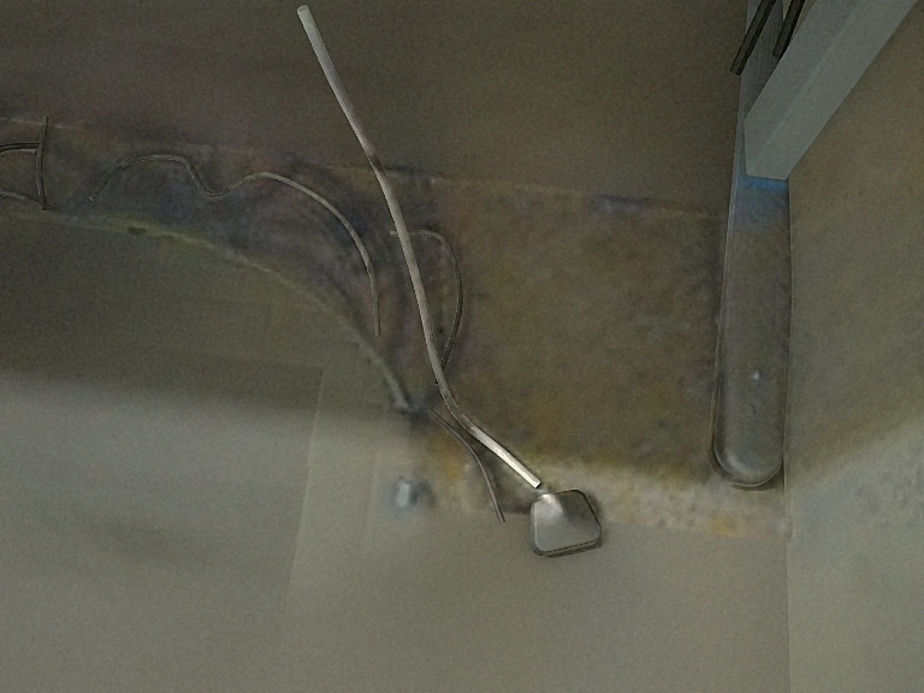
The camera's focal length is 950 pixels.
the grey box near 566,527 physical width (mm): 65
